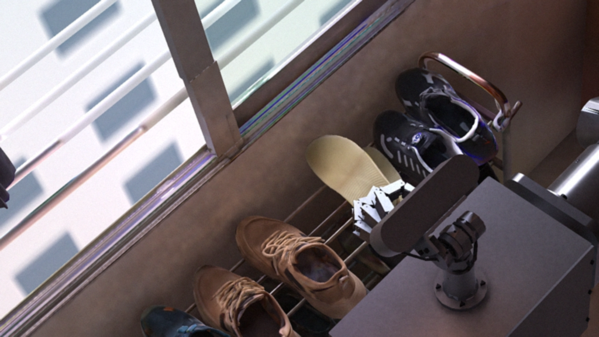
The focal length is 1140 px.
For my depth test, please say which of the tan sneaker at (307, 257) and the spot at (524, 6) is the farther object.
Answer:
the spot at (524, 6)
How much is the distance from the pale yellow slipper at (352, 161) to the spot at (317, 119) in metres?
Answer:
about 0.14 m
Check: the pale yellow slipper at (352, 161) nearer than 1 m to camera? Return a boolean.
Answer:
false
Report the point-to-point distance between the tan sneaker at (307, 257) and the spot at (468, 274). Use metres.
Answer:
about 0.83 m
